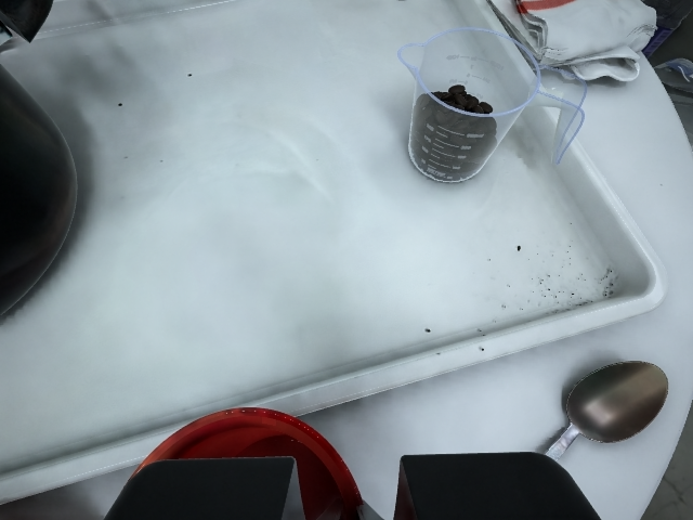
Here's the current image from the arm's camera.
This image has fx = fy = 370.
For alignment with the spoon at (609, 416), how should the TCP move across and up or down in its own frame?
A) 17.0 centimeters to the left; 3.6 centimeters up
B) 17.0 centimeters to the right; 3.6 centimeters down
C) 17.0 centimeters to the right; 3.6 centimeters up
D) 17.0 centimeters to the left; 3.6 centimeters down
B
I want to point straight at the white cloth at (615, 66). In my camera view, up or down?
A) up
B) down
A
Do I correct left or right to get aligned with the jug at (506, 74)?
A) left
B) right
B
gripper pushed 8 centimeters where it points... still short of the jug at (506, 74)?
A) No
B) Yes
B
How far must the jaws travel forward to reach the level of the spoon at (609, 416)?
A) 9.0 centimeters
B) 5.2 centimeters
A
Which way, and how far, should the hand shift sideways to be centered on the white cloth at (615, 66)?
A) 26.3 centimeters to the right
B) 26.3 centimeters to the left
A
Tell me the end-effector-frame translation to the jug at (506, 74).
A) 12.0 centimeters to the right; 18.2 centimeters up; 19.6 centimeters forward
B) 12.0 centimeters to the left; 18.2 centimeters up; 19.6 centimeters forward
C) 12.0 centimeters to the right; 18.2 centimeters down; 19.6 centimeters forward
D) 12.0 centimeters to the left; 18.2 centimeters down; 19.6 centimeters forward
A
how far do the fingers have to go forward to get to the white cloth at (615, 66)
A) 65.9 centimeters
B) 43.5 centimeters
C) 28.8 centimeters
C
